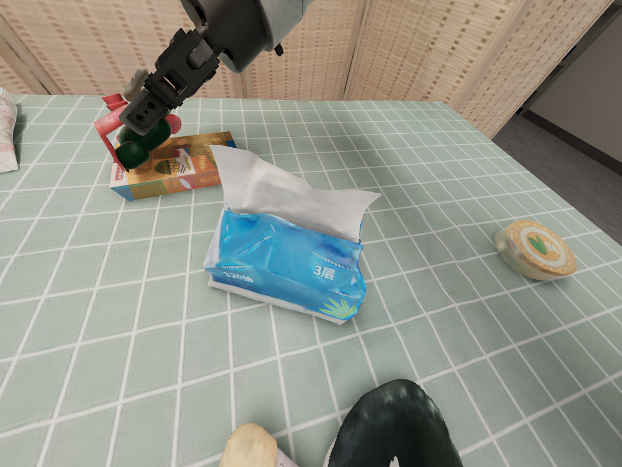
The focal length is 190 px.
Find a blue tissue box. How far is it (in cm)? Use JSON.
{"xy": [333, 288], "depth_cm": 14.6}
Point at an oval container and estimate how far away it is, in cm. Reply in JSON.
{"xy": [506, 255], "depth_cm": 24.7}
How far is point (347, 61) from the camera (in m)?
0.825
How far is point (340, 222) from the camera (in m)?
0.144
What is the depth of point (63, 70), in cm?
48.9
